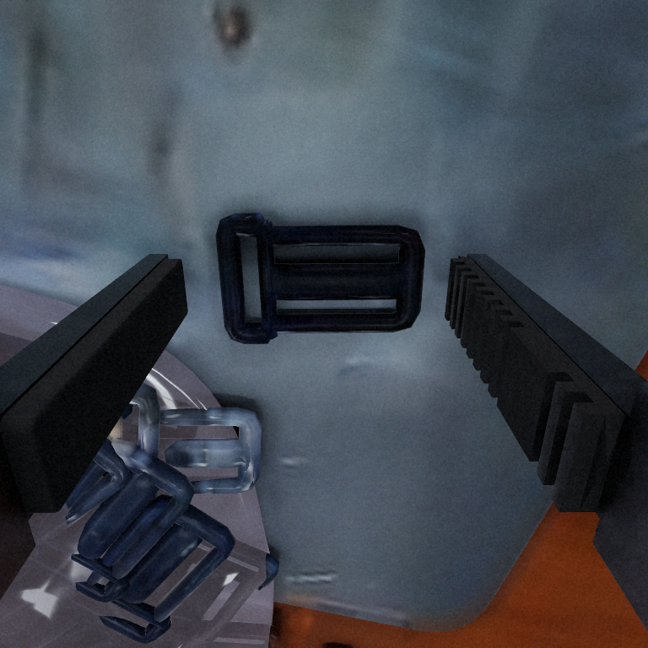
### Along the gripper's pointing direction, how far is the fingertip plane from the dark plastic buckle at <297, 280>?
0.3 inches

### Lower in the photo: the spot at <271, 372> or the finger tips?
the spot at <271, 372>

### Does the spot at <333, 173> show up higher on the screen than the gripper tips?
yes

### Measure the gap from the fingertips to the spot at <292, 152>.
1.1 inches

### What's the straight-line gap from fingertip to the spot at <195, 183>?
1.3 inches

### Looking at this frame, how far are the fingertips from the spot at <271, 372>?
1.2 inches

